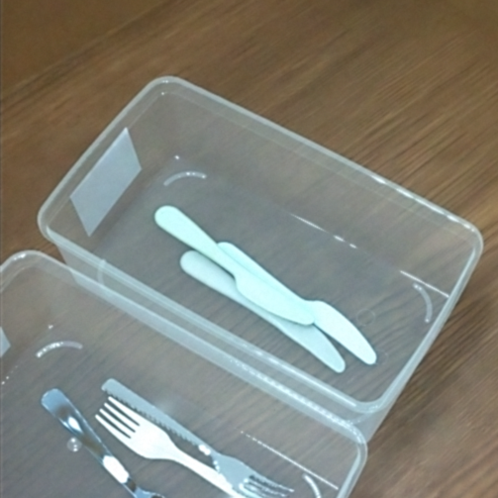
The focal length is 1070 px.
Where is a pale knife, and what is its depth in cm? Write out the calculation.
Location: (361, 348)
Edge pixels: (223, 242), (375, 354)
Span in the image = √((375 - 223)² + (354 - 242)²) = 189 px
True span ≈ 16.4 cm
Distance from the camera = focal length × true span / span in the image = 1070 × 16.4 / 189 = 92.8 cm
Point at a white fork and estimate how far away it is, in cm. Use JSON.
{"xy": [144, 436], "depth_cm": 84.4}
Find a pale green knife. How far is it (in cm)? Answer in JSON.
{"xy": [209, 249], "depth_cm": 91.1}
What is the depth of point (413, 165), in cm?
98.0
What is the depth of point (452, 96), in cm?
102.0
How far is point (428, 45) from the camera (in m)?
1.050
